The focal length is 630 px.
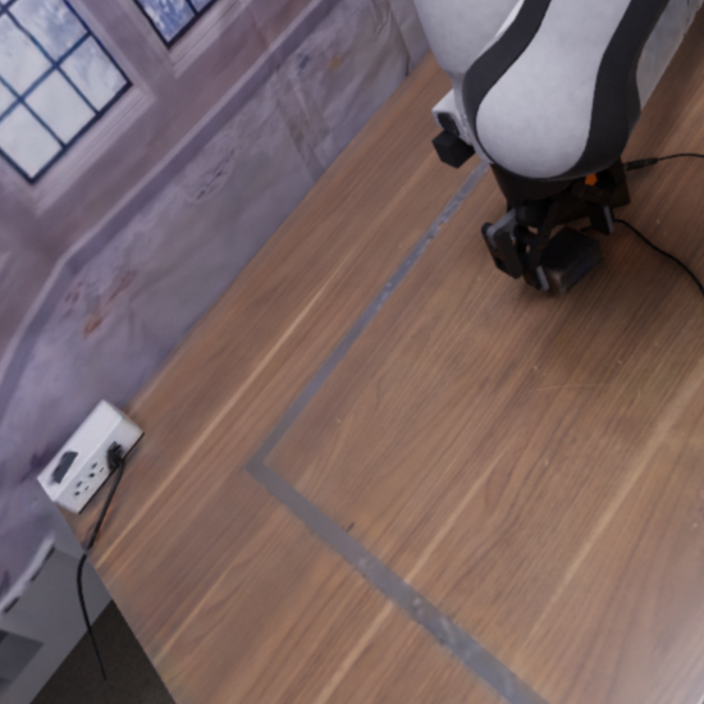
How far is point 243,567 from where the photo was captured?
0.65 metres

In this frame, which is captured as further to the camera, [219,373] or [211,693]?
[219,373]

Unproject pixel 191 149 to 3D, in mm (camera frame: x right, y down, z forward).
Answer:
(-213, -268, 824)

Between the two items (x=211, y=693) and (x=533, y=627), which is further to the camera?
(x=211, y=693)

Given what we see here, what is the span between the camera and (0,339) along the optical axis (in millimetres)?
764

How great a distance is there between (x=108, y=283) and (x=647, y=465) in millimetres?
663

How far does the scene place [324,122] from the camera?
3.193ft

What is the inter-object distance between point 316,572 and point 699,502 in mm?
331

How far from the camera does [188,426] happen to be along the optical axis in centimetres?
81.8

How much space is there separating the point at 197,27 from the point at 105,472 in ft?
1.92

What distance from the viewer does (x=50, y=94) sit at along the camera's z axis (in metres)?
0.69

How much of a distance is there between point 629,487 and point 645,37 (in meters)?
0.35

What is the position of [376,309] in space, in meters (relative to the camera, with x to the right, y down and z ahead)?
(0.029, -0.052, 0.778)

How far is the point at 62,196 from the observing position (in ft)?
2.41

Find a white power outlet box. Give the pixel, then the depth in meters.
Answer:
[90,461], 0.807 meters

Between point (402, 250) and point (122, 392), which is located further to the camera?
point (122, 392)

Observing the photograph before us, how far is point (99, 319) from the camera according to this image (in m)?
0.84

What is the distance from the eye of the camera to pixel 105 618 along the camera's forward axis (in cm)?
184.6
